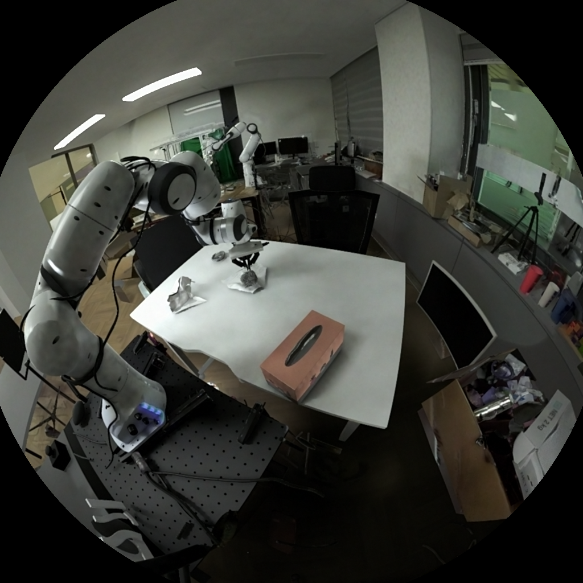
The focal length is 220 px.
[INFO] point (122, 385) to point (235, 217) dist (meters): 0.602
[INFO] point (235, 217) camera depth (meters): 0.691
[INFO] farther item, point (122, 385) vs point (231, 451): point (231, 451)
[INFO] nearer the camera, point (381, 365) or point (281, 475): point (381, 365)
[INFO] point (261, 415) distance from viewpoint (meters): 0.449
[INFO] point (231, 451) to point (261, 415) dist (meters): 0.117
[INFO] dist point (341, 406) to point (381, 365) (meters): 0.181
